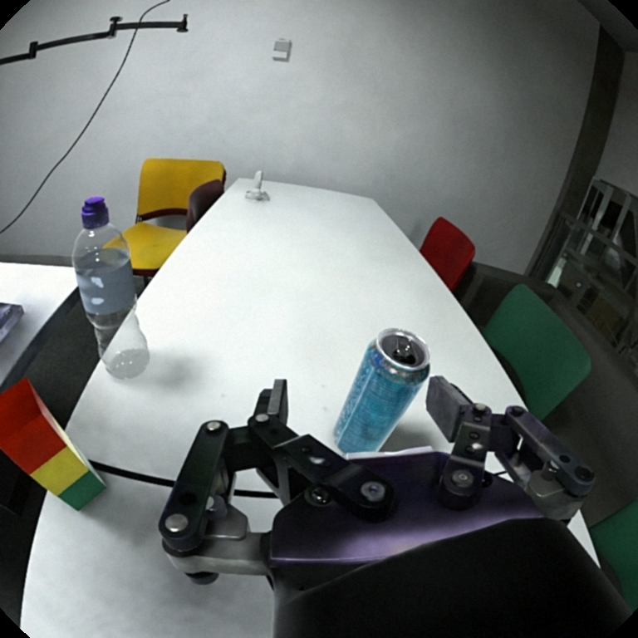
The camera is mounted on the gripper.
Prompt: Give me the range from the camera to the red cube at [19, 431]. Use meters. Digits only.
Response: 0.125

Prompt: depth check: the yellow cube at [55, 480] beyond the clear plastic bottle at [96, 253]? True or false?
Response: False.

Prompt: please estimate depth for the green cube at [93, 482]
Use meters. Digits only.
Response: 0.210

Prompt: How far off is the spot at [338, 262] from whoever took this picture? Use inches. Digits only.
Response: 30.3

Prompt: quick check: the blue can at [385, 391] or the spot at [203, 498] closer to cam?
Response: spot at [203, 498]

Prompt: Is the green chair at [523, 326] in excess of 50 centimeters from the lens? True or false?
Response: True.

